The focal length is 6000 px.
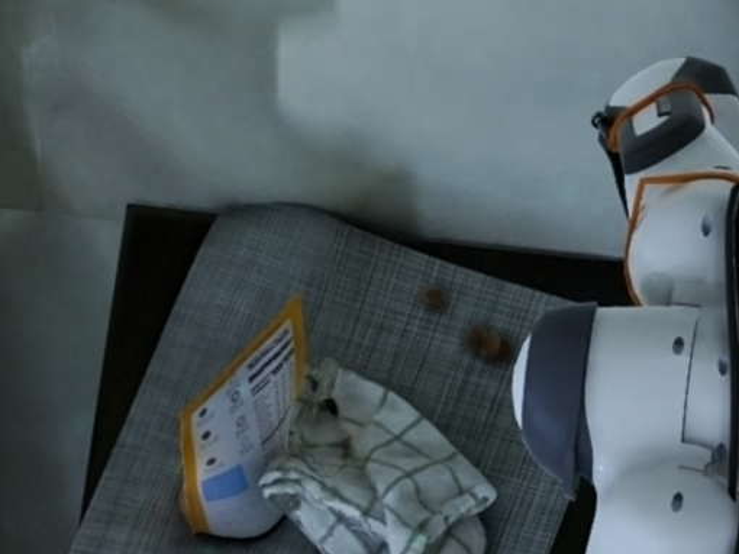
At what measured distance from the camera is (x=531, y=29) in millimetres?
4344

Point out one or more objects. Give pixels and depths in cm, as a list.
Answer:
- orange food pouch (236, 428): 428.1 cm
- checked white cloth (368, 506): 431.7 cm

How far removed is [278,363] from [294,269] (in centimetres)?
24.3

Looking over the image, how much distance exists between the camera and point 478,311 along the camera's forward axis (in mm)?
4508

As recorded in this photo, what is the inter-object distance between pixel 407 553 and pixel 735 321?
67.8 centimetres

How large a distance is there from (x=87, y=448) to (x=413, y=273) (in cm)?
42.9

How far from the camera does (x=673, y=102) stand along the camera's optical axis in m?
3.950

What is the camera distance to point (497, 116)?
174.37 inches

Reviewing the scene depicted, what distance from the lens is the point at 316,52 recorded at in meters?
4.396

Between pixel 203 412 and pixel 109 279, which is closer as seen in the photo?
pixel 203 412

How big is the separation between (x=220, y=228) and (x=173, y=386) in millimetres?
144

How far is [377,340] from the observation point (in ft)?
14.728

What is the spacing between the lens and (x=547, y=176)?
14.693 ft

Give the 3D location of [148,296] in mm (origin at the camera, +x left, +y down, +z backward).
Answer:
(166, 15, -4511)

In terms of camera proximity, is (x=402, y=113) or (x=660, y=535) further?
(x=402, y=113)

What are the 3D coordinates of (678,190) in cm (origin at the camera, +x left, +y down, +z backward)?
(-19.4, -5.4, -376.6)

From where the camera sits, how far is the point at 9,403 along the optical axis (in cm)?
480.0
